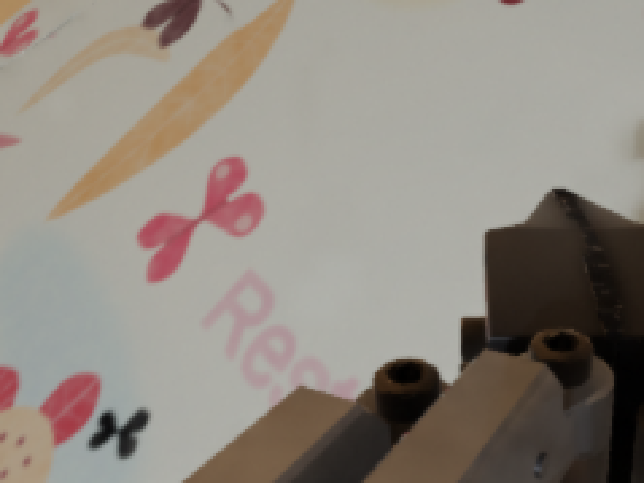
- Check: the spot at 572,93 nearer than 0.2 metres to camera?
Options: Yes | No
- No
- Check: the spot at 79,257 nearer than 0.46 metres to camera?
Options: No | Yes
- No
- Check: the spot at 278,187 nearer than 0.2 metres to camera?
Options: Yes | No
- No
